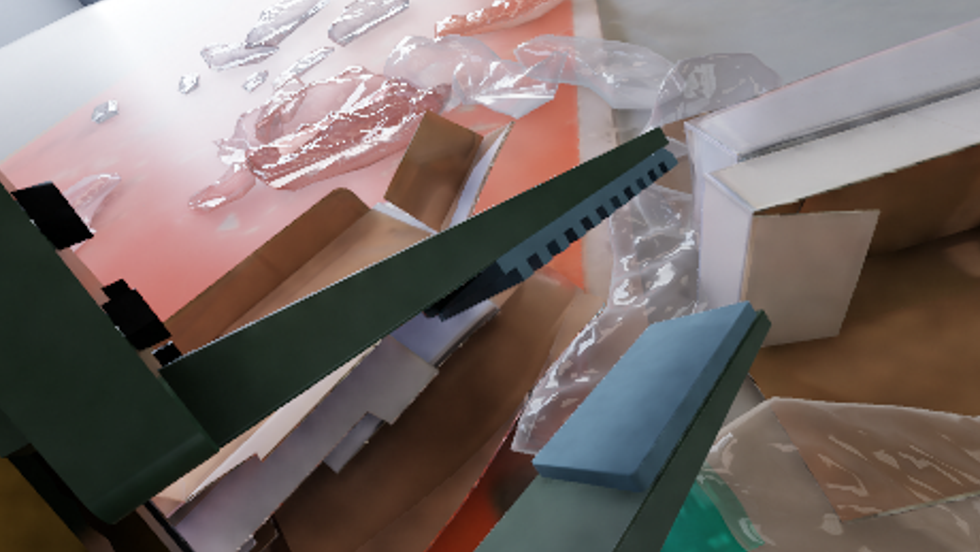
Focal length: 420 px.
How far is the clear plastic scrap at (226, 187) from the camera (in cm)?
53.5
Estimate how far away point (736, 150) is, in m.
0.201
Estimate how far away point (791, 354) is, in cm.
22.2
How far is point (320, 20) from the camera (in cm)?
105.6
